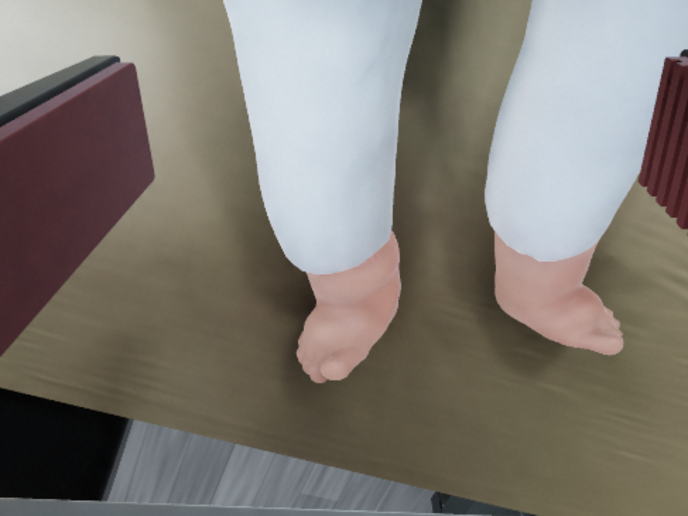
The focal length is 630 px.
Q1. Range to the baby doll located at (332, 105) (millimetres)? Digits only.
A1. 182

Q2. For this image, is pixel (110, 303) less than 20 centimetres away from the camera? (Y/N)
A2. N.

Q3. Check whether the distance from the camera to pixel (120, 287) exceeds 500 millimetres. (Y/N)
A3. N.

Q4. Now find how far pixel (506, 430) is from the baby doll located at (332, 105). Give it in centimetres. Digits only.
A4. 24.1

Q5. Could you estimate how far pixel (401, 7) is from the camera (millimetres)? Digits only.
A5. 171

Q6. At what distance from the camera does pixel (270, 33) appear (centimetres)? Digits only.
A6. 16.8

